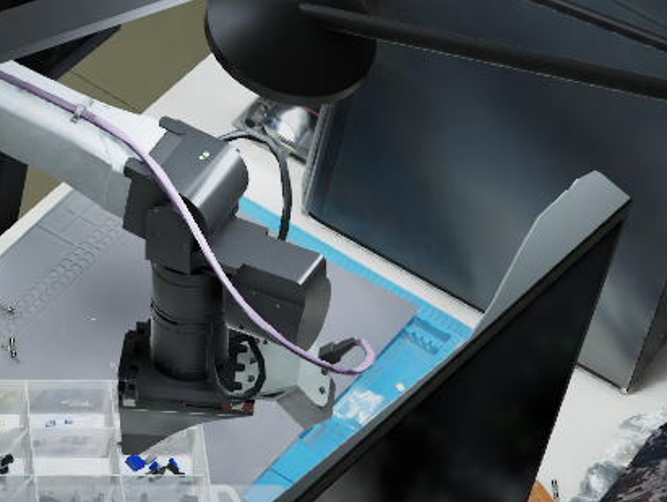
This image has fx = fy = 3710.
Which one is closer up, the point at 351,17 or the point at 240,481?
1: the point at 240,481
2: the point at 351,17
2
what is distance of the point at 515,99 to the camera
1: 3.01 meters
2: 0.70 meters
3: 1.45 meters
1
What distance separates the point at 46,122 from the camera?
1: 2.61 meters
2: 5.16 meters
1
